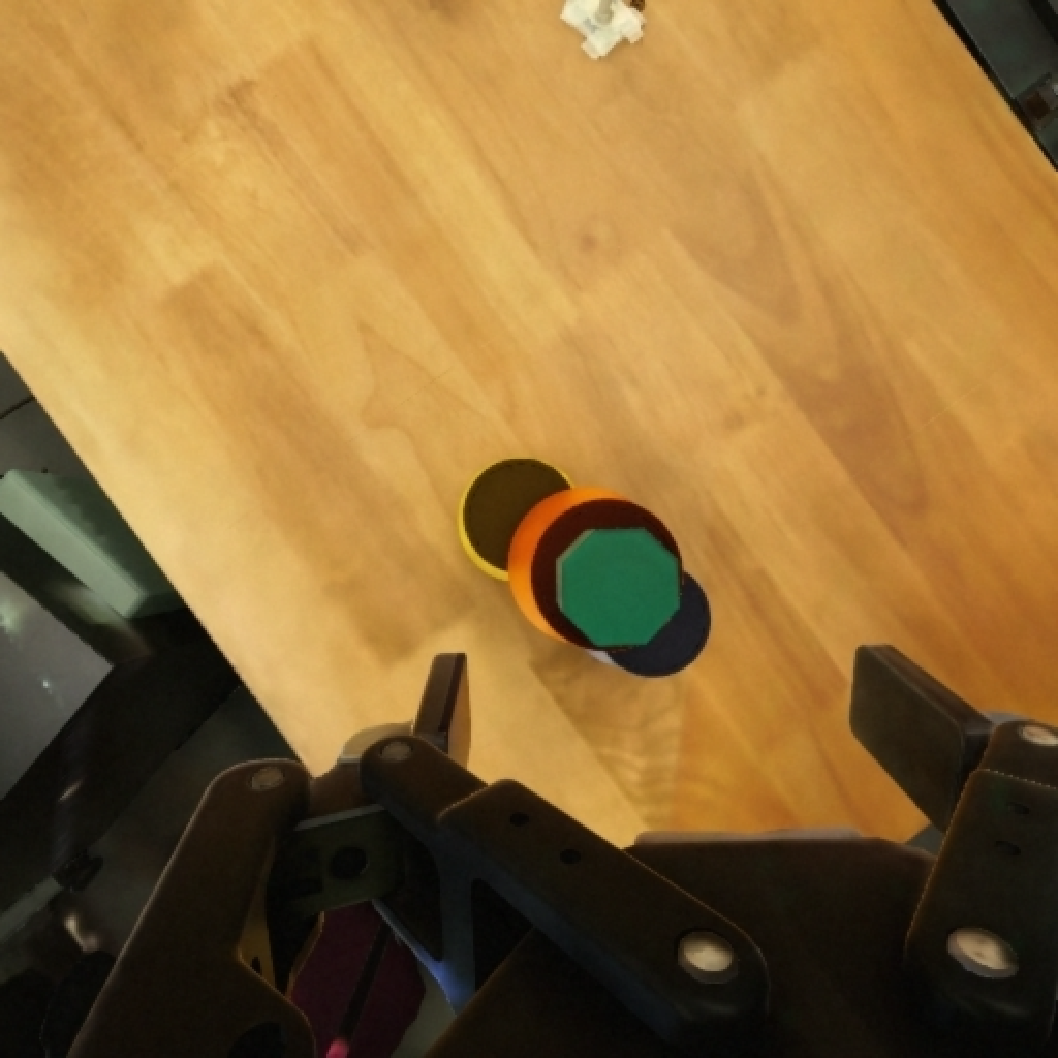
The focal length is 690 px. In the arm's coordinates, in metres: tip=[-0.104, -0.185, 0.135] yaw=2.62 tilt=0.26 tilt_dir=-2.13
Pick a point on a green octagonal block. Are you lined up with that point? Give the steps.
Green octagonal block: at (629, 571)
Going straight down, the gripper lands at: (619, 631)
Offset right in the picture: about 0.004 m
Offset up in the picture: about 0.019 m
Picture right, in the arm's axes = (cos(yaw), sin(yaw)) = (cos(2.62), sin(2.62)) = (-0.867, 0.498)
Picture up, in the arm's axes = (-sin(yaw), cos(yaw)) = (-0.498, -0.867)
Move = offset right * picture right + offset up * picture up = 0.004 * (-0.867, 0.498) + 0.019 * (-0.498, -0.867) = (-0.013, -0.014) m
Target = tip + move = (-0.104, -0.185) + (-0.013, -0.014) = (-0.117, -0.199) m
Distance to move = sqrt((-0.013)^2 + (-0.014)^2) = 0.019 m
Lined up (within 0.02 m)? 0.019 < 0.02, so yes
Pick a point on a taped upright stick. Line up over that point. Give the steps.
Taped upright stick: at (612, 19)
Going straight down, the gripper lands at: (619, 631)
Offset right in the picture: about 0.033 m
Offset up in the picture: about 0.351 m
Picture right, in the arm's axes = (cos(yaw), sin(yaw)) = (cos(2.62), sin(2.62)) = (-0.867, 0.498)
Picture up, in the arm's axes = (-sin(yaw), cos(yaw)) = (-0.498, -0.867)
Move = offset right * picture right + offset up * picture up = 0.033 * (-0.867, 0.498) + 0.351 * (-0.498, -0.867) = (-0.203, -0.288) m
Target = tip + move = (-0.104, -0.185) + (-0.203, -0.288) = (-0.307, -0.473) m
Distance to move = sqrt((-0.203)^2 + (-0.288)^2) = 0.352 m
Lined up before the move (within 0.02 m)? 0.352 >= 0.02, so no
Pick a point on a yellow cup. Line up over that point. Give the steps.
Yellow cup: at (509, 488)
Going straight down, the gripper lands at: (619, 631)
Offset right in the picture: about -0.036 m
Offset up in the picture: about 0.055 m
Picture right, in the arm's axes = (cos(yaw), sin(yaw)) = (cos(2.62), sin(2.62)) = (-0.867, 0.498)
Picture up, in the arm's axes = (-sin(yaw), cos(yaw)) = (-0.498, -0.867)
Move = offset right * picture right + offset up * picture up = -0.036 * (-0.867, 0.498) + 0.055 * (-0.498, -0.867) = (0.004, -0.066) m
Target = tip + move = (-0.104, -0.185) + (0.004, -0.066) = (-0.100, -0.251) m
Distance to move = sqrt(0.004^2 + (-0.066)^2) = 0.066 m
Lined up before the move (within 0.02 m)? 0.066 >= 0.02, so no
